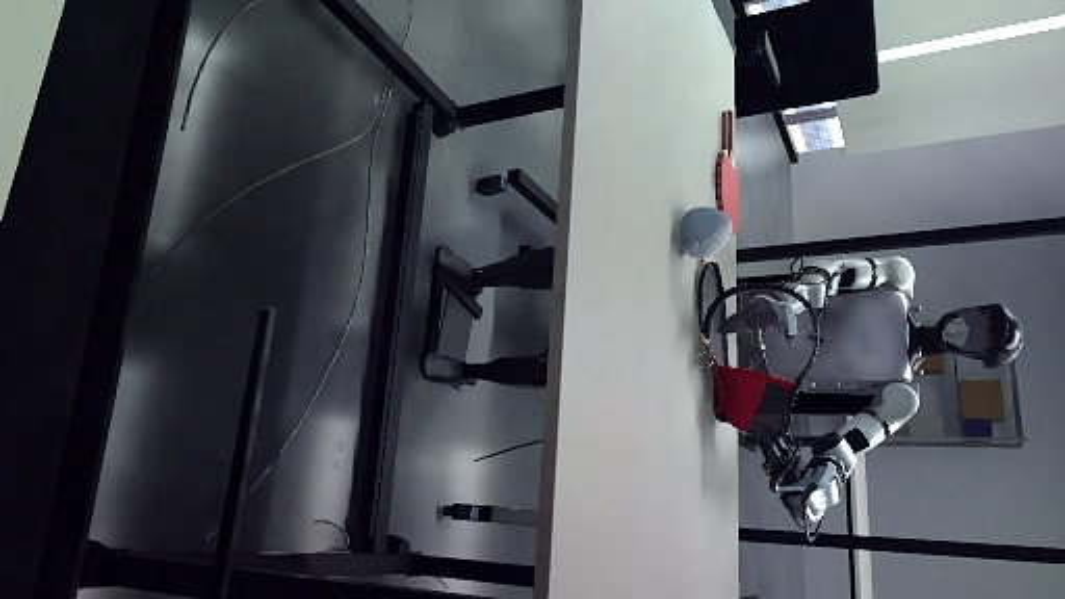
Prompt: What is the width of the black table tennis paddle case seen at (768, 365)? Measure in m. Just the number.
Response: 0.17

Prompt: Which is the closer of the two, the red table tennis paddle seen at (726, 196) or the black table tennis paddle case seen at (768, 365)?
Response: black table tennis paddle case

